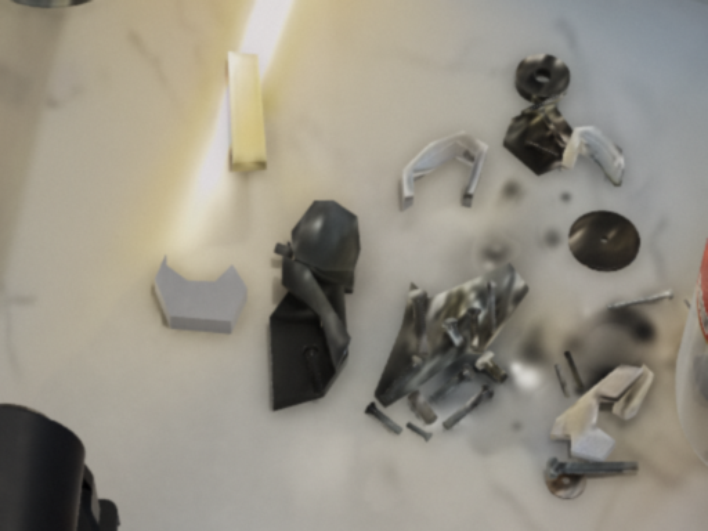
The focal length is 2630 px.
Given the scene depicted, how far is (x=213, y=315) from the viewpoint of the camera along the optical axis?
134.0 centimetres

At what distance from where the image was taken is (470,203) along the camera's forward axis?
1.40 m

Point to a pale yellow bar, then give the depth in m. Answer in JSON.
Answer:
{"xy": [249, 107], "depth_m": 1.422}

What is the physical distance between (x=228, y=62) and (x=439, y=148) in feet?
0.42

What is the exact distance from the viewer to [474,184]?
139.2 centimetres

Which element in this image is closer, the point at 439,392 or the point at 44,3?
the point at 439,392

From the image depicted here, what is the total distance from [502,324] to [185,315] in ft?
0.53

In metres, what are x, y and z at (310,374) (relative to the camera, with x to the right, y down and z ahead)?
(-0.022, 0.055, 1.324)

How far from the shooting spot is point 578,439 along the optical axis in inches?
51.58

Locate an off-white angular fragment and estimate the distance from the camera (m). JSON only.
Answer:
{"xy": [582, 430], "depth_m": 1.312}

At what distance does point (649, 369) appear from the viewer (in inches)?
52.62

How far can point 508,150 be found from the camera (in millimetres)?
1422

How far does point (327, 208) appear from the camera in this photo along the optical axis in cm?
137.0

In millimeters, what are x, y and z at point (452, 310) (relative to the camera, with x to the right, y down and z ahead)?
(51, 23, 1358)

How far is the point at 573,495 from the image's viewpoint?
129.9 cm

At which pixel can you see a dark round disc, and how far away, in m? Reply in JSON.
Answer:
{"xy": [602, 221], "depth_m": 1.394}

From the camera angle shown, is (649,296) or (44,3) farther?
(44,3)

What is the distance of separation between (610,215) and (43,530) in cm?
52.9

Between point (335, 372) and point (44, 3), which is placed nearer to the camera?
point (335, 372)

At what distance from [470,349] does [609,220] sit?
112 millimetres
